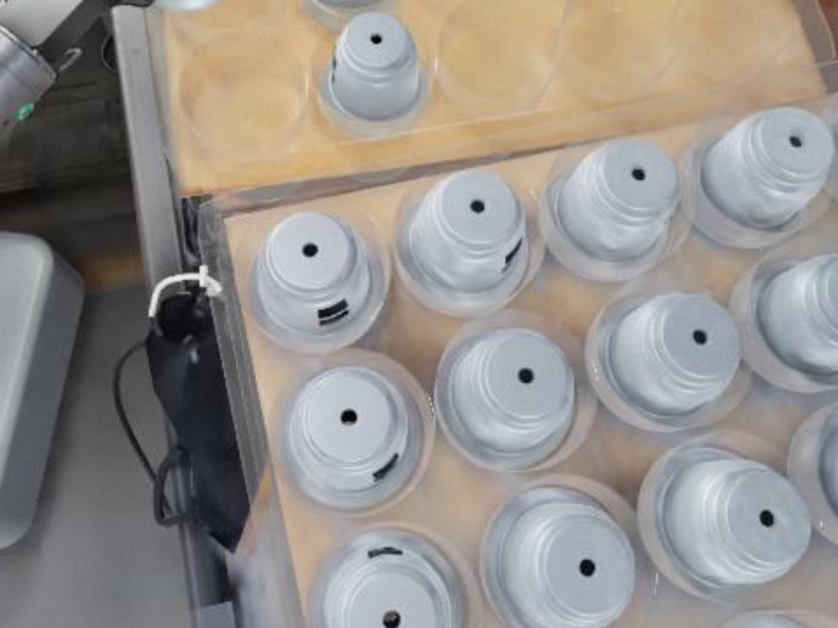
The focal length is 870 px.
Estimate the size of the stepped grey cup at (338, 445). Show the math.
True size ≈ 9.0 cm
Opposite edges: (299, 486), (400, 384)
Size in the image = √((400 − 299)² + (486 − 384)²) = 144 px
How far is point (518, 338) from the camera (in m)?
0.508
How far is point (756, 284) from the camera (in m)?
0.602
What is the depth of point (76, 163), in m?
1.661
